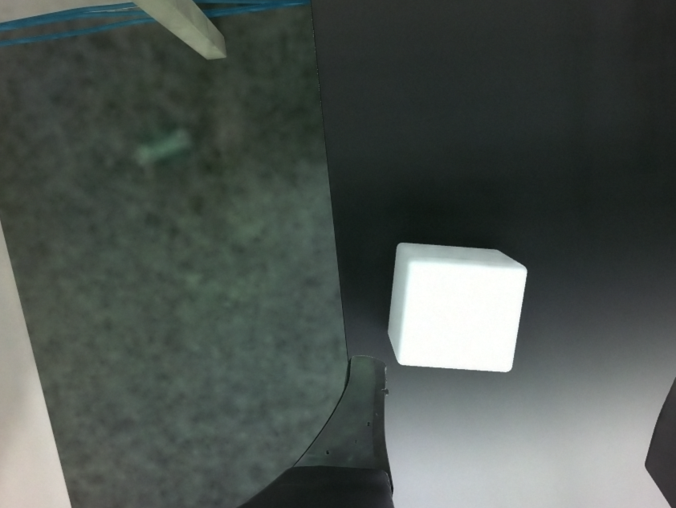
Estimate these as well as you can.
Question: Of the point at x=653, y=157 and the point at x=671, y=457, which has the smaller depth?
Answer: The point at x=671, y=457

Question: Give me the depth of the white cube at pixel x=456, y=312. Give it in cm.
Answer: 15.4 centimetres

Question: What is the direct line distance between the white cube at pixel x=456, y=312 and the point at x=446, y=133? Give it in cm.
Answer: 5.7 centimetres

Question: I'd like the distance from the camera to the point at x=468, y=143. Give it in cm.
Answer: 17.2 centimetres

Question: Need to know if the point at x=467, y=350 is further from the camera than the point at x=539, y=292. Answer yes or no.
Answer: No

